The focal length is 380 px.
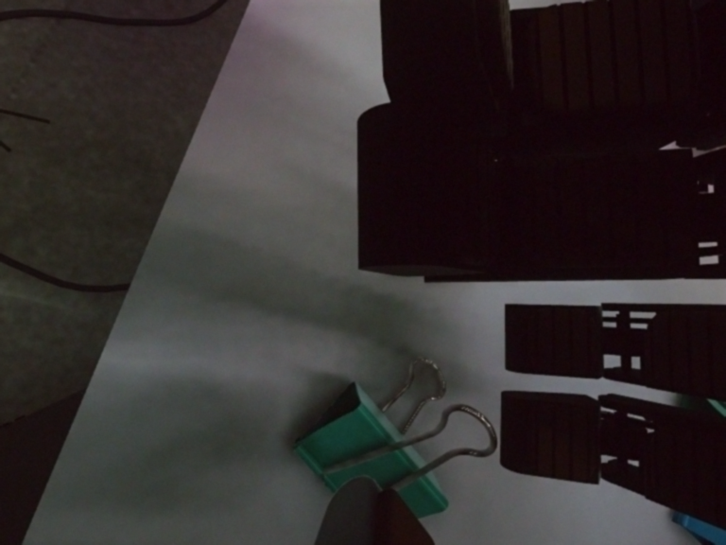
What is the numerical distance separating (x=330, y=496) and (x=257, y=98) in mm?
135

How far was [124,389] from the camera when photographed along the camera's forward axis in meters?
0.10

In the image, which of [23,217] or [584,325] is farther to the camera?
[23,217]

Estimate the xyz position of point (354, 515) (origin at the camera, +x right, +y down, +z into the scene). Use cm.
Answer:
(-0.2, 4.7, 7.4)

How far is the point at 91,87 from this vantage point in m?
0.69

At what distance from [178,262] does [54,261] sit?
681 mm

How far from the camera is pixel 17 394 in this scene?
577 mm

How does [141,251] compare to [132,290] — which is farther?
[141,251]

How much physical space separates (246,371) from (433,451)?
2.90 inches

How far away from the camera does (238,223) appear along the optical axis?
12.3cm

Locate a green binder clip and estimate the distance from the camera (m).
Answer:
(325, 448), 0.114 m

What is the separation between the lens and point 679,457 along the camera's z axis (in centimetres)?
8.4

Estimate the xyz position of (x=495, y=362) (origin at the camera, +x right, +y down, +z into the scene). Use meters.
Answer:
(0.055, 0.037, 0.156)

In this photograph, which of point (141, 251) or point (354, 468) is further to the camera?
point (141, 251)

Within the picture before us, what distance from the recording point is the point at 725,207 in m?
0.06

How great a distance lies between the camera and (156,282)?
11.1cm

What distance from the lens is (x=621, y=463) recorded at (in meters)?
0.10

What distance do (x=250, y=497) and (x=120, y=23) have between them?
0.92 metres
